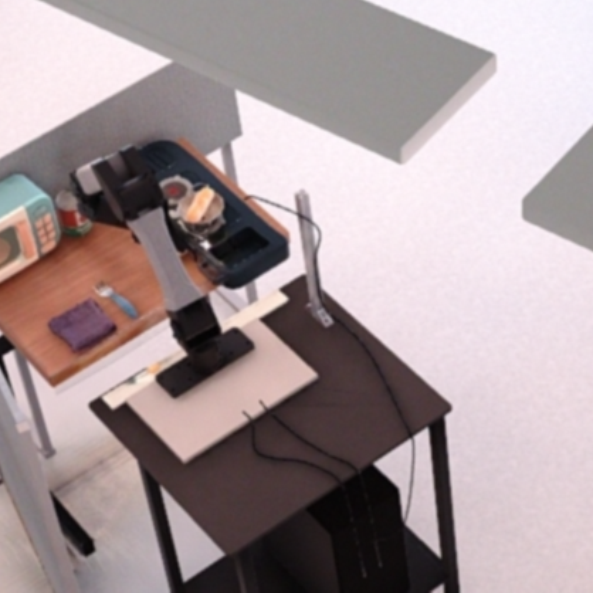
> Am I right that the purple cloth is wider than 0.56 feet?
no
